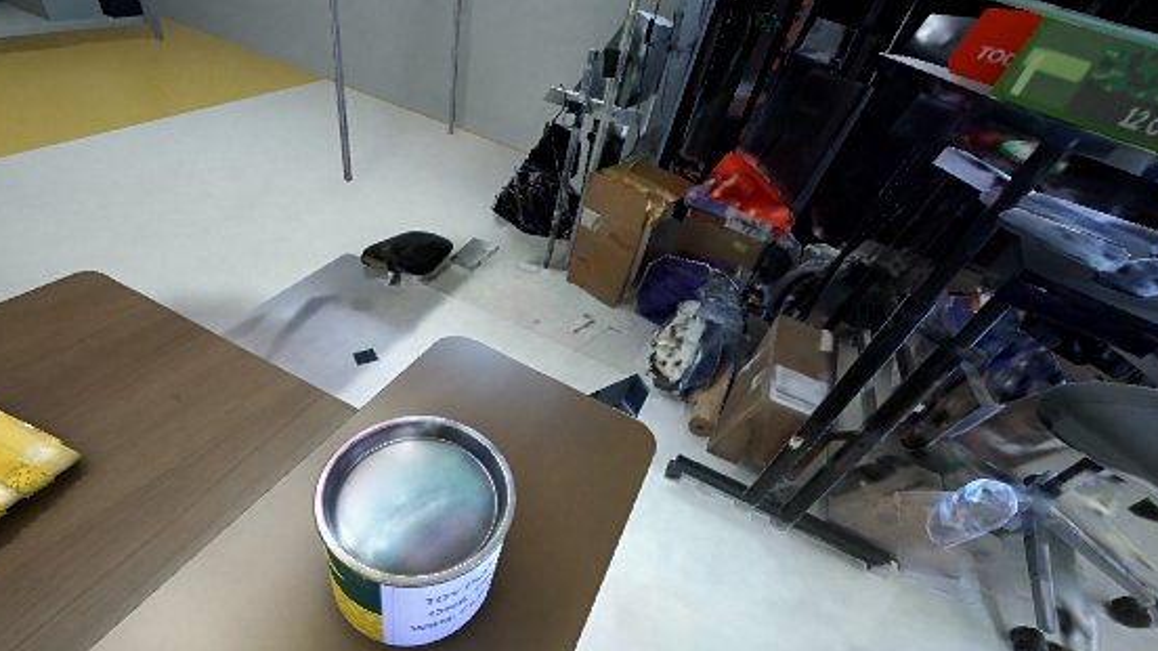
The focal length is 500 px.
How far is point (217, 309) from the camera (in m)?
1.47
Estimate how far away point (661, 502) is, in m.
1.28
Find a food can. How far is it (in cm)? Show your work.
Position in the image: (408, 477)
Opposite edges: (392, 420), (450, 633)
Size in pixels = sqrt((450 - 392)^2 + (633 - 420)^2) = 221 px
Real size ≈ 8.2 cm
Distance = focal length * real size / size in pixels = 500 * 8.2 / 221 = 18.6 cm
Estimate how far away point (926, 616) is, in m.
1.19
